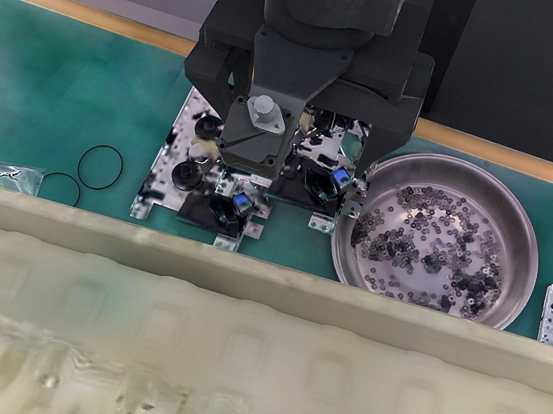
- distance from camera to the spot at pixel (154, 328)? Answer in centimeters. A rough figure will do. Number only.
= 24
- dist the small washers at (461, 274) to the spot at pixel (329, 343)? Answer in centimeters. A rough figure will do. Number only.
= 21
- Say which is more distant from the camera: the metal dish at (445, 171) or the spot at pixel (339, 402).
= metal dish at (445, 171)
